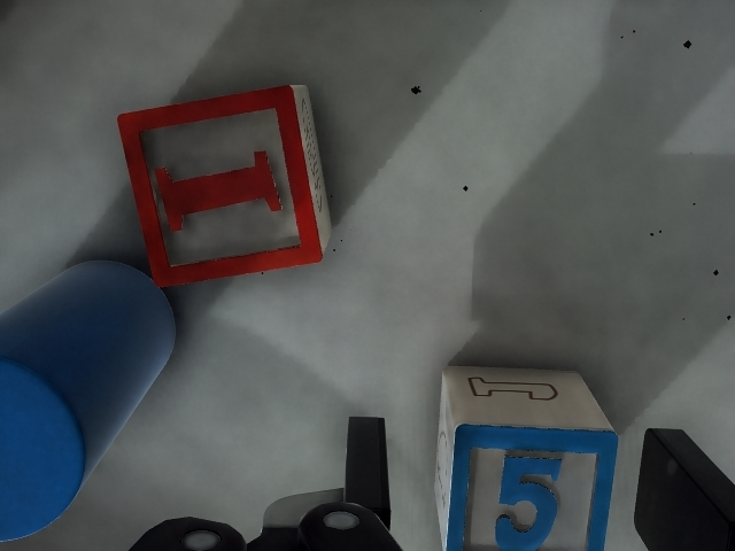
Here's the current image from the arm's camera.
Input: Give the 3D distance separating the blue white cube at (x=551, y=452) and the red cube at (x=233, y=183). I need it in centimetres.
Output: about 7.4 cm
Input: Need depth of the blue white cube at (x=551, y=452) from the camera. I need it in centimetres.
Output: about 15.3 cm
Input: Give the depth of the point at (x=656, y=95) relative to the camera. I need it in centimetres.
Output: about 16.7 cm
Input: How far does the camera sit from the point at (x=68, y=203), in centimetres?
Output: about 17.1 cm
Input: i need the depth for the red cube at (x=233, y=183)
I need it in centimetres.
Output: about 14.0 cm
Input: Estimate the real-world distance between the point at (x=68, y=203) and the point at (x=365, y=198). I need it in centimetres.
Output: about 6.0 cm
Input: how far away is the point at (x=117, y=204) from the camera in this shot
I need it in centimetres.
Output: about 17.1 cm
